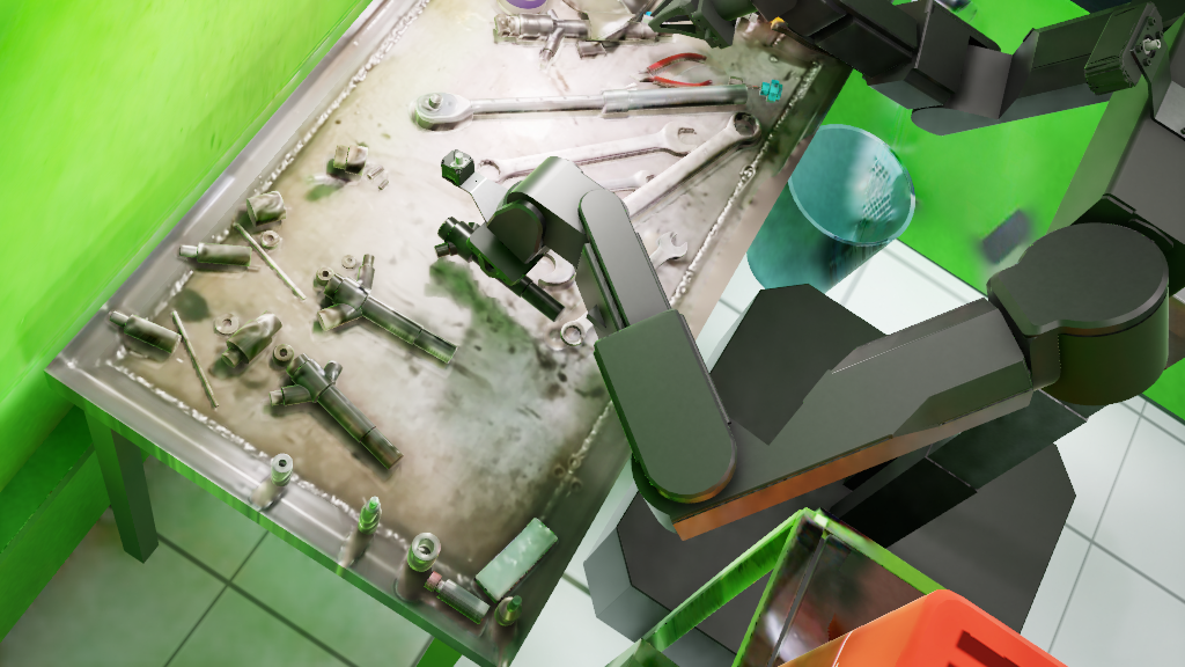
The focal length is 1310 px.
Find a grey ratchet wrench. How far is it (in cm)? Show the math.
Position in the image: (454, 117)
Edge pixels: (414, 112), (735, 104)
Apparent span = √((735 − 414)² + (112 − 104)²) = 321 px
True span ≈ 40.2 cm
Depth = focal length × true span / apparent span = 1310 × 40.2 / 321 = 164.1 cm
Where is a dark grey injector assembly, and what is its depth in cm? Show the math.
Position in the image: (552, 30)
Edge pixels: (541, 14), (545, 64)
Apparent span = √((545 − 541)² + (64 − 14)²) = 50 px
True span ≈ 6.4 cm
Depth = focal length × true span / apparent span = 1310 × 6.4 / 50 = 167.7 cm
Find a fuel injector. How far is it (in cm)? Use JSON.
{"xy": [353, 293], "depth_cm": 138.6}
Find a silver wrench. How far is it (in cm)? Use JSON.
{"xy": [618, 147], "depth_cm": 157.2}
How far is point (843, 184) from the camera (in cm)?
238.1
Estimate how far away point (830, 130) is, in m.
2.26
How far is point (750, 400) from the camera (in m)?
2.04
